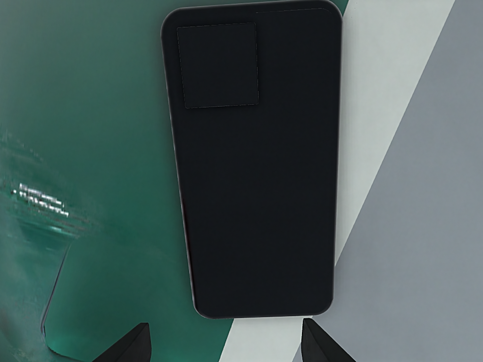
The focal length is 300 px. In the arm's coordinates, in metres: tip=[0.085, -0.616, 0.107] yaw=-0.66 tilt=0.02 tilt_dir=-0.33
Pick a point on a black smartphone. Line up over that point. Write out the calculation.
Black smartphone: pixel (262, 70)
Where the gripper would land: (229, 253)
Gap right in the image ≈ 0.017 m
Gap up in the image ≈ 0.093 m
Image right, in the arm's axes = (cos(yaw), sin(yaw)) = (cos(-0.66), sin(-0.66)) = (0.790, -0.613)
Image up, in the arm's axes = (-sin(yaw), cos(yaw)) = (0.613, 0.790)
Move = gap right × image right + gap up × image up = 0.017 × (0.790, -0.613) + 0.093 × (0.613, 0.790) = (0.070, 0.063) m
Target = tip + move = (0.085, -0.616) + (0.070, 0.063) = (0.155, -0.553) m
Length of the move = √(0.070² + 0.063²) = 0.094 m
Lined up before moving (within 0.02 m)? 0.094 ≥ 0.02, so no
